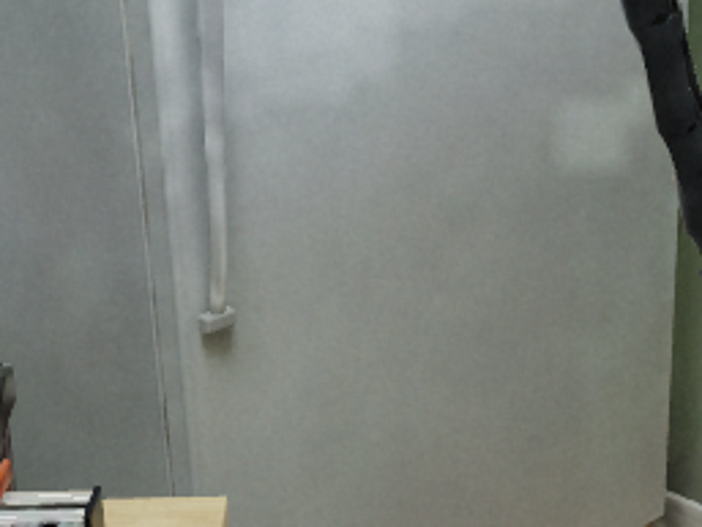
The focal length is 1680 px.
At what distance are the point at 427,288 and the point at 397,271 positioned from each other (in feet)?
0.173

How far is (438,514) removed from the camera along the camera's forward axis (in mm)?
1912

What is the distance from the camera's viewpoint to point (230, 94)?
1567mm

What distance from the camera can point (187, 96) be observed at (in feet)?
5.037

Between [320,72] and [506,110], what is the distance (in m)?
0.273

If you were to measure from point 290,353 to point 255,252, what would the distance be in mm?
122

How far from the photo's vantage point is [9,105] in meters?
1.729

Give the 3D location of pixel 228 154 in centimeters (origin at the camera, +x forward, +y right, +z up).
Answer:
(158.2, -11.2, 9.9)

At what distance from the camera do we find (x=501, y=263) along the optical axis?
6.163ft

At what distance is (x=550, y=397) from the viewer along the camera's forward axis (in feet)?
6.559

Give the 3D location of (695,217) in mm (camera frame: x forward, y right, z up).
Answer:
(308, 63, 9)

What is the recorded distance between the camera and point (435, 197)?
178.1 centimetres

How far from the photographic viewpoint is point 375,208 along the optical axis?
5.663 feet

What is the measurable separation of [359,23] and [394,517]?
21.87 inches

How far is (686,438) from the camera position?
2317 millimetres

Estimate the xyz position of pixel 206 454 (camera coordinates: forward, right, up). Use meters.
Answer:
(1.652, -0.141, -0.187)
